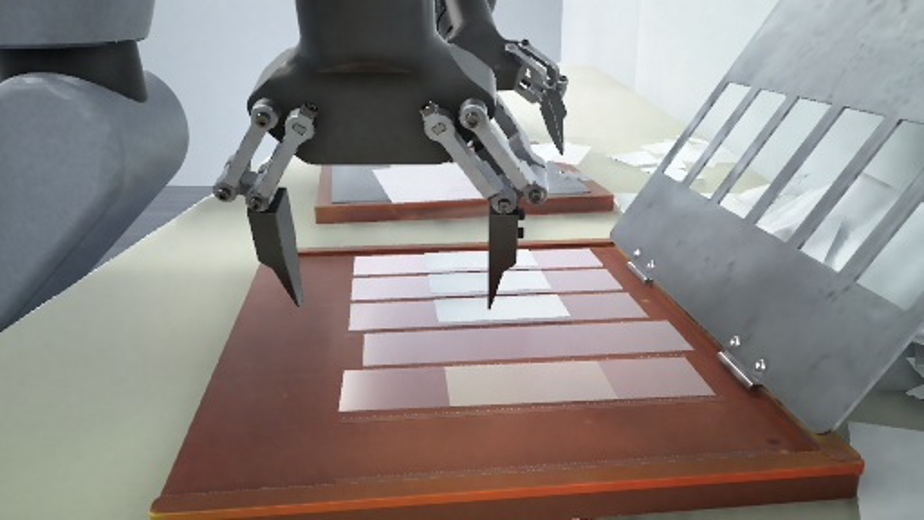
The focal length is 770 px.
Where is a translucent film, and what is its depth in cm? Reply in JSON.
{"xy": [625, 304], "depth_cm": 46.1}
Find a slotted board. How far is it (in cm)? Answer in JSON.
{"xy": [267, 417], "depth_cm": 33.9}
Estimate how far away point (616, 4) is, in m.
2.006
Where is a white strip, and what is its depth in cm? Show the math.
Pixel: (511, 307)
Opposite edges: (436, 310), (564, 305)
Size in the image = √((564 - 436)² + (310 - 305)²) = 128 px
Physical size ≈ 7.6 cm
Distance from the camera = focal length · physical size / size in the image = 770 · 7.6 / 128 = 45.7 cm
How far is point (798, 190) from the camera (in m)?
0.764
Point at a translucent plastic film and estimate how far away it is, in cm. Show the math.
Pixel: (479, 383)
Opposite edges: (341, 391), (698, 375)
Size in the image = √((698 - 341)² + (391 - 375)²) = 357 px
Physical size ≈ 17.2 cm
Distance from the camera = focal length · physical size / size in the image = 770 · 17.2 / 357 = 37.1 cm
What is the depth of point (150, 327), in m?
0.466
